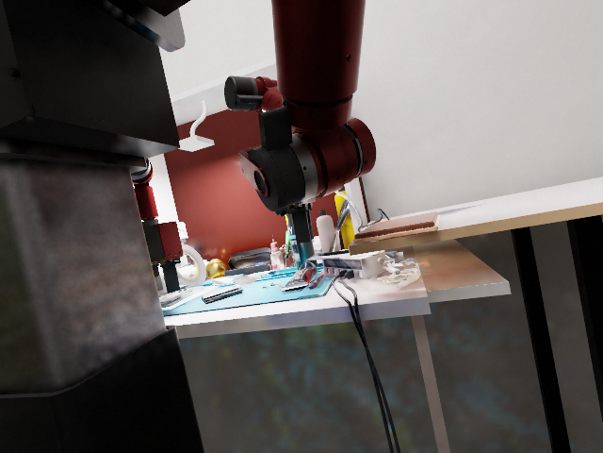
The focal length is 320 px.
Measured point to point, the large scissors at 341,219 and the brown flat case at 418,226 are 37.0 cm apart.
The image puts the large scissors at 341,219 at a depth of 81.6 cm.
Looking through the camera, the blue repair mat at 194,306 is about 69.7 cm away.
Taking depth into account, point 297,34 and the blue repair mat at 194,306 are 59.2 cm apart.
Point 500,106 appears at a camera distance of 85.0 cm.
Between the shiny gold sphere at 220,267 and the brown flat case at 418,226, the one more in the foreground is the brown flat case.
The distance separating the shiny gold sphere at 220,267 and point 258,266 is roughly 13.7 cm.
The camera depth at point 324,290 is 58.0 cm.
